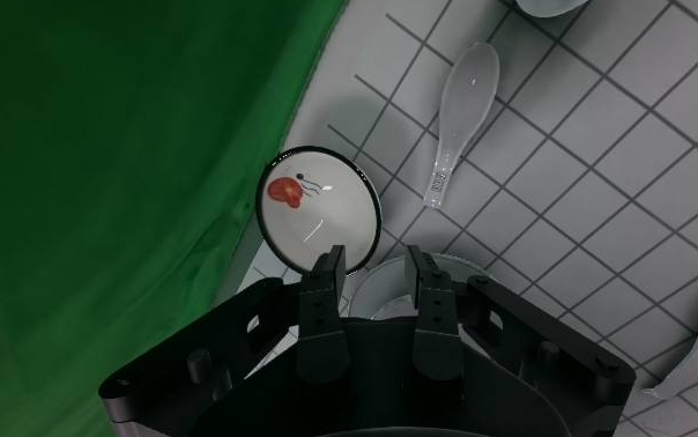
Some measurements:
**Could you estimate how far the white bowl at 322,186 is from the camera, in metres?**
The depth is 0.25 metres.

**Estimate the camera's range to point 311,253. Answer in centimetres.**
Somewhere near 26 centimetres.

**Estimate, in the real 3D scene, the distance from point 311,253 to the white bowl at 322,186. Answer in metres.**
Around 0.07 metres, point to point.

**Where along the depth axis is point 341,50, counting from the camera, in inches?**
Roughly 9 inches from the viewpoint.

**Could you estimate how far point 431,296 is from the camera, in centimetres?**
Looks like 9 centimetres.

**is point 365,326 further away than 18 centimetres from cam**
no

